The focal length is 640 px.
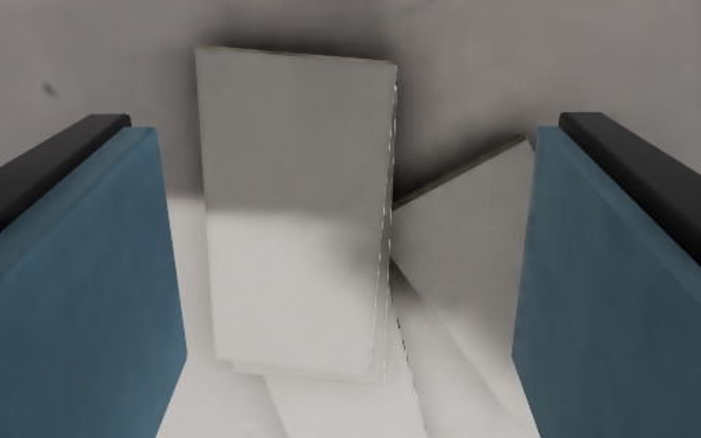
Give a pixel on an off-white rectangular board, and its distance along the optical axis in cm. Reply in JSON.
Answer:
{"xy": [290, 307], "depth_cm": 13.9}

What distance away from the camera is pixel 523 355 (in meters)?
0.070

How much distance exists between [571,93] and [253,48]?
0.061 metres

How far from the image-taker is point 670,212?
0.042 m

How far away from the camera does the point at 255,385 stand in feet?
0.542

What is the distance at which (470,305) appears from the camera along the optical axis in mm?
142

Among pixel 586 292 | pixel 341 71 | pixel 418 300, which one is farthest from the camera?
pixel 418 300

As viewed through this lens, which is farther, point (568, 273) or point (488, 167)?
point (488, 167)

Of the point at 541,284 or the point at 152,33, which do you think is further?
the point at 152,33

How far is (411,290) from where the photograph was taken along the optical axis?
0.485 ft

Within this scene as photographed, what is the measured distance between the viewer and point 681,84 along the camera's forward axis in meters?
0.120

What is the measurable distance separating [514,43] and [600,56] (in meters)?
0.016

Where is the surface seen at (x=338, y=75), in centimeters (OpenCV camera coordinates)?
(-0.2, -2.5, 11.3)

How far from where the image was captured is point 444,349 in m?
0.157

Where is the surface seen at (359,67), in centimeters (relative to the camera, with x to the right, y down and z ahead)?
(0.2, -2.6, 11.2)

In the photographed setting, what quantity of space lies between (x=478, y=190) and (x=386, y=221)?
0.019m

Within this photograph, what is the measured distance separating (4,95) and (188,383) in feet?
0.270

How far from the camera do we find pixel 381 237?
0.419 ft
